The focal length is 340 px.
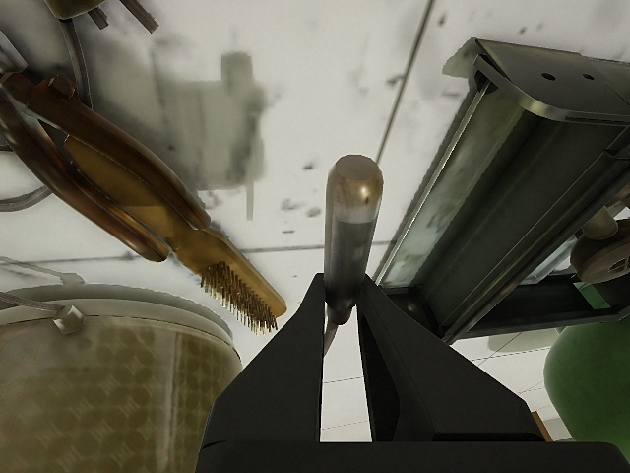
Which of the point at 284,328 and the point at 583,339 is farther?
the point at 583,339

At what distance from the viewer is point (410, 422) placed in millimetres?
70

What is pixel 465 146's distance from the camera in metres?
0.247

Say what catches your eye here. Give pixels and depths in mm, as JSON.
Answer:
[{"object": "thin cord", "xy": [70, 32], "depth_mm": 148}, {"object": "brown handled pliers", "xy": [13, 99], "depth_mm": 161}]

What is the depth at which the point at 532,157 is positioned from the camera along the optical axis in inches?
9.90

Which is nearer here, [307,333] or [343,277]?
[307,333]

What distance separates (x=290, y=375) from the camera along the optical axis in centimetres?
6.9

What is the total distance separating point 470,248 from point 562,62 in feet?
0.554

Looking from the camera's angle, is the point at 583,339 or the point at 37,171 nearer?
the point at 37,171

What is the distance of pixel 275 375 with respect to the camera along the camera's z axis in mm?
69

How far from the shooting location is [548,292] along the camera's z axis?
0.437 meters

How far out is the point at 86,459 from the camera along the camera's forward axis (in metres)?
0.209

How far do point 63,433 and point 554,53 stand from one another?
37.7cm

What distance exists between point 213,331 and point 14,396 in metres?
0.148

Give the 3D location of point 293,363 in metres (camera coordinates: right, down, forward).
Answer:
(-0.005, 0.027, 0.074)

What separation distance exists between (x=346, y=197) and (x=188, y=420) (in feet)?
0.818

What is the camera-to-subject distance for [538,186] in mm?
251

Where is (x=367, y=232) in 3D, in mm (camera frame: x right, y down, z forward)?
(15, -1, 99)
